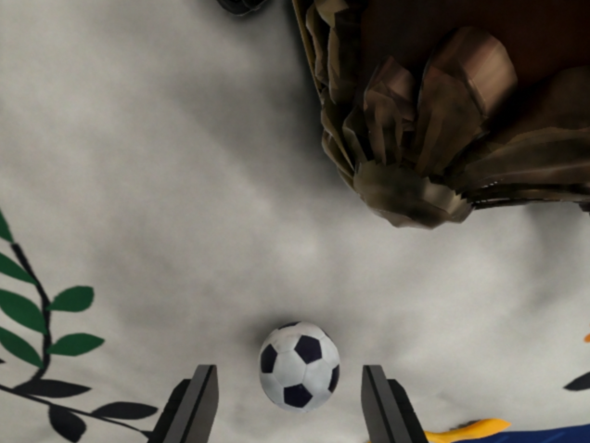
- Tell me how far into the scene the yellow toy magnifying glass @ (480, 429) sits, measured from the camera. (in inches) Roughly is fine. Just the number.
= 7
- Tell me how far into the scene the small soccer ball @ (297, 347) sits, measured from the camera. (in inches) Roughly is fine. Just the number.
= 5
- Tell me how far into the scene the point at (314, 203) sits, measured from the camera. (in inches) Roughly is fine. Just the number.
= 4
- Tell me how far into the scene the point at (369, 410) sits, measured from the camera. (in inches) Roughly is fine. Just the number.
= 5
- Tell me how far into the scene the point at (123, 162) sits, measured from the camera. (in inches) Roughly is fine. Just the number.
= 4
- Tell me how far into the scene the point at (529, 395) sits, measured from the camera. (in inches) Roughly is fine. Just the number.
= 7
